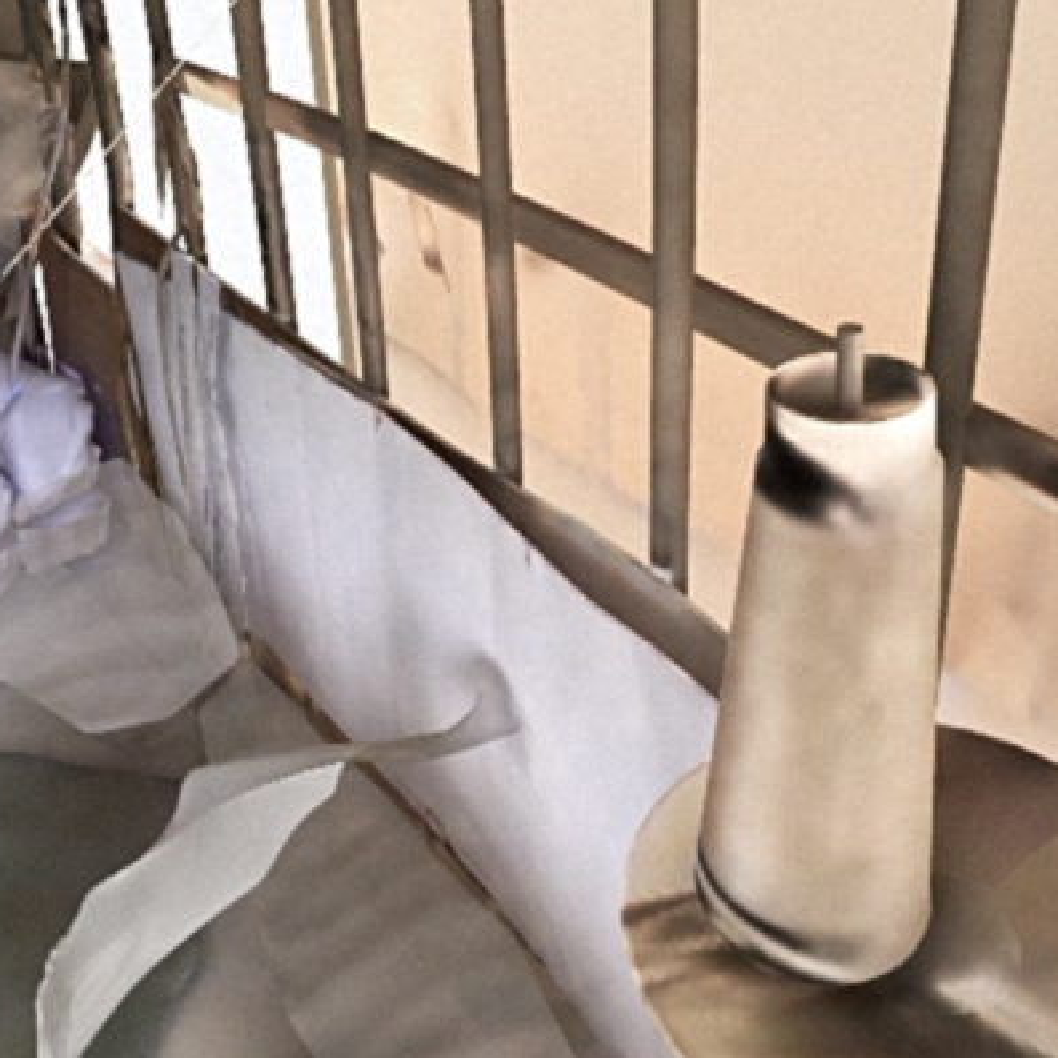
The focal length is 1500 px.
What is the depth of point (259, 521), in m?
0.839
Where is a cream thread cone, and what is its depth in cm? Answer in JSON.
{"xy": [840, 587], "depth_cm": 28.0}
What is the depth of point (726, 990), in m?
0.322
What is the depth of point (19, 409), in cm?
103.3
